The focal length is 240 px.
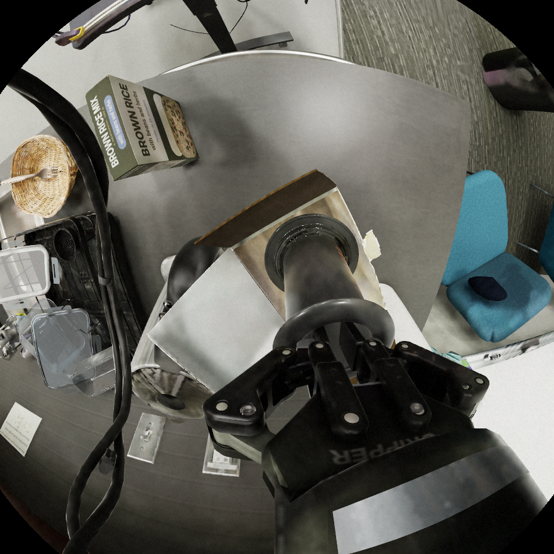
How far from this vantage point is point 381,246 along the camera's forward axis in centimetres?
38.4

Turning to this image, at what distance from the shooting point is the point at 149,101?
0.607ft

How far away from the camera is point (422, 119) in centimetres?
27.1

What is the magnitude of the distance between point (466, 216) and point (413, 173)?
28.11 inches

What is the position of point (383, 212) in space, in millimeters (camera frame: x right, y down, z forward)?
(176, -109, 355)

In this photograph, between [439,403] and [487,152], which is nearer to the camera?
[439,403]

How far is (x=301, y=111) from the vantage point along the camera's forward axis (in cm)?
28.2

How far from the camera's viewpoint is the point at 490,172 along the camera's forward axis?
0.647m

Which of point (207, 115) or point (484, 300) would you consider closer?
point (207, 115)

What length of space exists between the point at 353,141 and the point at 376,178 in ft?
0.228

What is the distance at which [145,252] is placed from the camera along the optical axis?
0.389m

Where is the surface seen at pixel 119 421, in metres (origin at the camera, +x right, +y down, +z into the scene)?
(-0.079, 0.070, 0.082)

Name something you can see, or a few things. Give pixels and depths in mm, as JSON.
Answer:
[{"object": "brown wicker basket", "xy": [66, 181], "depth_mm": 302}, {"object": "plastic lid", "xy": [12, 285], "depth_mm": 263}]

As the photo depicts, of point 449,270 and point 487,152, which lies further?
point 487,152

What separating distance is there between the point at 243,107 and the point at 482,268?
1193mm

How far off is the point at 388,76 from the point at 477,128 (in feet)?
4.564

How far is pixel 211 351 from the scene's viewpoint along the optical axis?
196 millimetres

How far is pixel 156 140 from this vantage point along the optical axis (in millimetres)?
194
